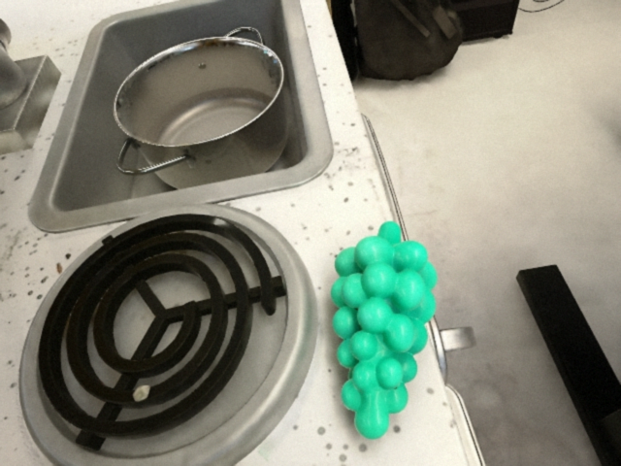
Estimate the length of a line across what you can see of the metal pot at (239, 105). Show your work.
Actual size ≈ 12.2 cm
Edge pixels: (119, 126), (283, 94)
Size in the image = √((283 - 119)² + (126 - 94)²) = 167 px
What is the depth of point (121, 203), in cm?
24.9
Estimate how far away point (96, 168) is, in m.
0.313
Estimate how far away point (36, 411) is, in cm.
17.3
